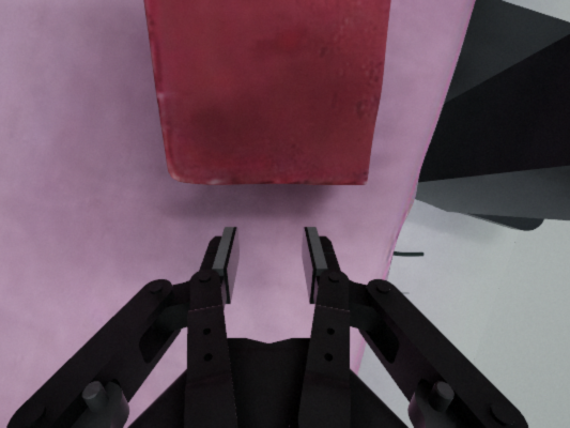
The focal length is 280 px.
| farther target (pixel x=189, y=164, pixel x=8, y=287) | pixel x=8, y=287 |
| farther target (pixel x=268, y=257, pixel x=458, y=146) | pixel x=458, y=146 |
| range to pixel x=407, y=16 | 21.4cm |
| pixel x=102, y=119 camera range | 20.6cm |
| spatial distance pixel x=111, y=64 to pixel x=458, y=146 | 40.2cm |
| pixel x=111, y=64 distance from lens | 20.5cm |
